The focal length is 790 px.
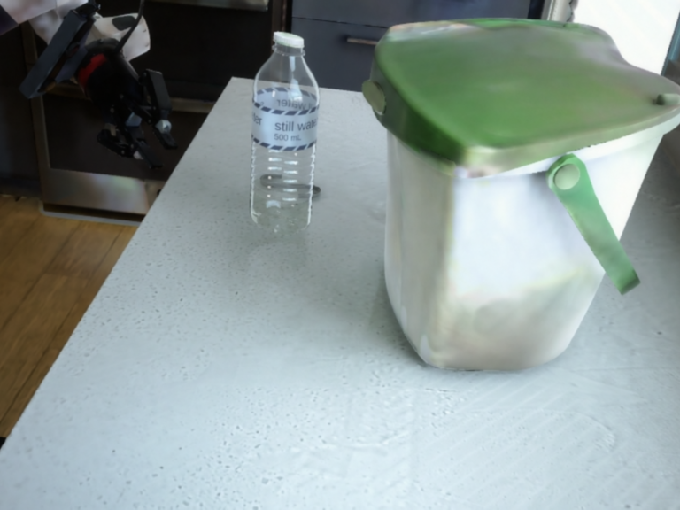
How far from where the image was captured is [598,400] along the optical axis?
2.080ft

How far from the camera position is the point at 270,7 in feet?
7.100

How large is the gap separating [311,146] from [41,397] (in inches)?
13.24

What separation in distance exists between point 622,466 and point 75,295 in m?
1.911

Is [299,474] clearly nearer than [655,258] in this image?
Yes

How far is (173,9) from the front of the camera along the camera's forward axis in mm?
2180

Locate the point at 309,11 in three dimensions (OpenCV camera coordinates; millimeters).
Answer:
(-85, -680, 2227)

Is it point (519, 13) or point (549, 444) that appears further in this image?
point (519, 13)

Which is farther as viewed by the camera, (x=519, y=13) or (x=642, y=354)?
(x=519, y=13)

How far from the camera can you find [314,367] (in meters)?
0.638

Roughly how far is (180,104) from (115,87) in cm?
122.7

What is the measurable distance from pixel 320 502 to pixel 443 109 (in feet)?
0.910

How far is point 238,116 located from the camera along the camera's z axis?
1.068m

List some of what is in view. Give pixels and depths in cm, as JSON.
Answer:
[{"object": "white bin", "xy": [471, 110], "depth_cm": 54.3}, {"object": "clear plastic water bottle", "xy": [285, 190], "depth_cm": 77.5}]

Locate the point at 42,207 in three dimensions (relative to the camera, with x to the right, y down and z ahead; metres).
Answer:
(-0.974, -0.155, 2.631)

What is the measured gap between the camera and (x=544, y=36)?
648 millimetres

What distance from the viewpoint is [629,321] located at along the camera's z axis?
2.407 ft

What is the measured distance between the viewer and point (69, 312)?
2165 millimetres
